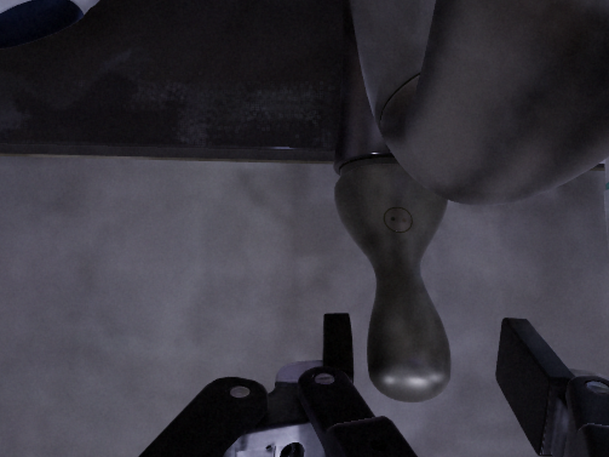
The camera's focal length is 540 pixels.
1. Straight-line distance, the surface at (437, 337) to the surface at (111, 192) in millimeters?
approximately 250 millimetres
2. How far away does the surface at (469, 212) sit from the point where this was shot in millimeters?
approximately 335 millimetres
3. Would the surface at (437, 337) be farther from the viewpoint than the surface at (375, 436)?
yep
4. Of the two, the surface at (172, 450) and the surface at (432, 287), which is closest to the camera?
the surface at (172, 450)
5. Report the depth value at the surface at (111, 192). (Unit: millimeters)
approximately 343 millimetres
